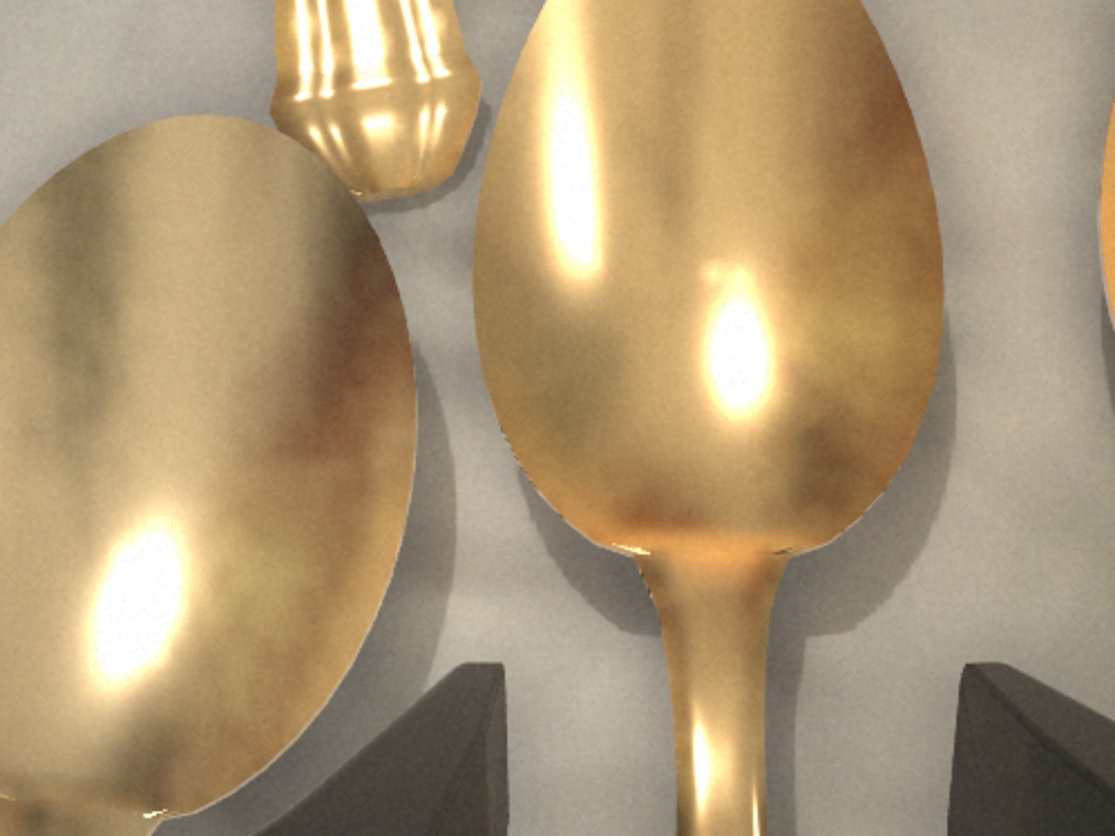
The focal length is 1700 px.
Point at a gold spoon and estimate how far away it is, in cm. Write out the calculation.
Location: (718, 103)
Endpoints: (478, 353), (940, 353)
Apparent span = 940 - 478 = 462 px
Real span ≈ 3.3 cm
Depth = focal length * real span / apparent span = 1700 * 3.3 / 462 = 12.1 cm
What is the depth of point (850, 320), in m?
0.127
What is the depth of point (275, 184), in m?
0.128
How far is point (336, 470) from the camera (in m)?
0.123
